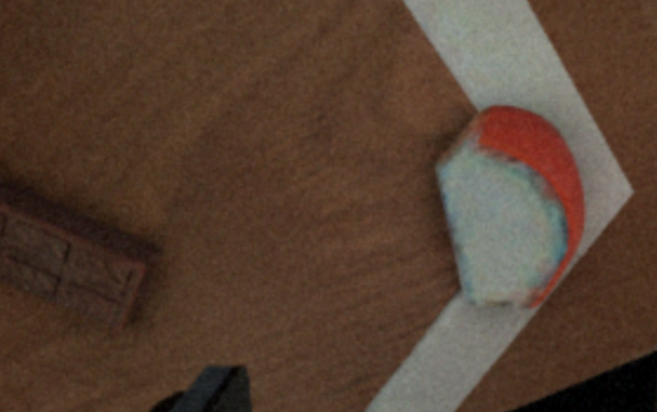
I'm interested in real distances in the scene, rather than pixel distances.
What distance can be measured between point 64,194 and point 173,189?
1.40 inches

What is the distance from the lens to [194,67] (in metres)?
0.244

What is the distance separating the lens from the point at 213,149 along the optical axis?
0.254m

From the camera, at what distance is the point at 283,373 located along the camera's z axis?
28.5cm

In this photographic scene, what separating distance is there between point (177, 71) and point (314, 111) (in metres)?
0.041

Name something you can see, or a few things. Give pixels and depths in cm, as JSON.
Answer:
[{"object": "brown chocolate bar", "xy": [93, 274], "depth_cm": 26.4}]

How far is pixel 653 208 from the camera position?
23.8 cm

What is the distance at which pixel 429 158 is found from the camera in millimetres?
243

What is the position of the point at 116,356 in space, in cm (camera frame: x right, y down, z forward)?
(-7.4, 5.5, 29.3)

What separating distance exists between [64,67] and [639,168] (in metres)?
0.175

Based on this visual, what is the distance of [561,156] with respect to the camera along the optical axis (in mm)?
218

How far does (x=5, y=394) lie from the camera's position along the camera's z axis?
30.7 cm

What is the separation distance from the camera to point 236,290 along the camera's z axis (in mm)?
274

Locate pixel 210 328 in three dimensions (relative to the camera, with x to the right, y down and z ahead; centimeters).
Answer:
(-4.0, 4.3, 28.2)
